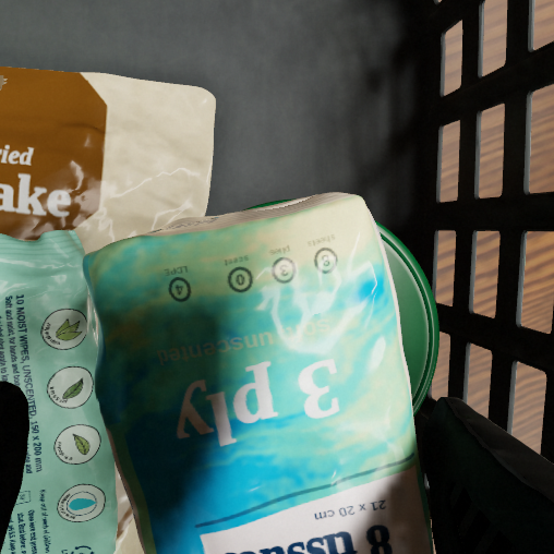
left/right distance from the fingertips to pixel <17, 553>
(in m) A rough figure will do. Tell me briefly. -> Close to 0.07 metres to the left.
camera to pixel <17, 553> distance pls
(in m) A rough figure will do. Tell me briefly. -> 0.16 metres or so.
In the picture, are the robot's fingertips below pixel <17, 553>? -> No.
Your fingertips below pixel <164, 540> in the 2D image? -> No.
